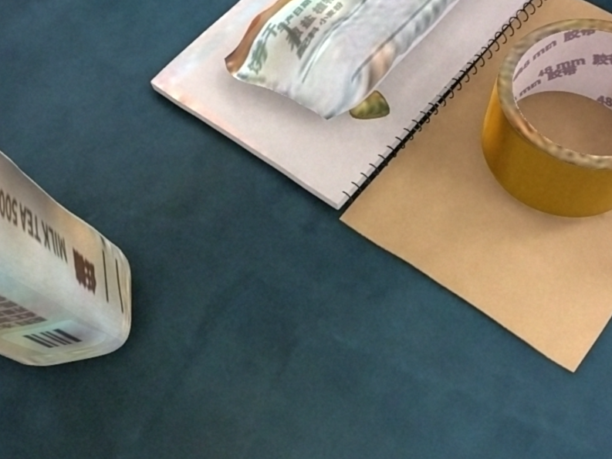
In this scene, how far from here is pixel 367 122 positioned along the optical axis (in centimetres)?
32.0

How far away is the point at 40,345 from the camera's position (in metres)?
0.254

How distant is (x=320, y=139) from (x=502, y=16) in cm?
14.1

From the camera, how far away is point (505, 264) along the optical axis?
11.04 inches

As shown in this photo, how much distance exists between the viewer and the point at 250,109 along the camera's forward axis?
0.334 metres

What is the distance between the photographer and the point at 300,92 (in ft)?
1.042

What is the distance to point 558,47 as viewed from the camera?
0.950 ft

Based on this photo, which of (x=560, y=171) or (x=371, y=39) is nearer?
(x=560, y=171)

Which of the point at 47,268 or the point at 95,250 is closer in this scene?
the point at 47,268

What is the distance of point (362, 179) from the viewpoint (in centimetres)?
30.8

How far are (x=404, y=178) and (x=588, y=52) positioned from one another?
0.384ft

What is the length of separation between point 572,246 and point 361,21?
168mm

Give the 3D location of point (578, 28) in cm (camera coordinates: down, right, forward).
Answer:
(-10.3, 13.9, 27.9)

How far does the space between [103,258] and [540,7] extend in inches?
11.91

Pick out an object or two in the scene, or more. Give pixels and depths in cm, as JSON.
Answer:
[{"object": "yellow tape roll", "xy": [606, 64], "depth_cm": 29.2}]

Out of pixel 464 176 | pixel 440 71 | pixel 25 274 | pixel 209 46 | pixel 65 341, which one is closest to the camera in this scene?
pixel 25 274

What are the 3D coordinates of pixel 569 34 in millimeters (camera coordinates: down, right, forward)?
(-101, 136, 282)

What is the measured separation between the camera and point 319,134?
32.1 centimetres
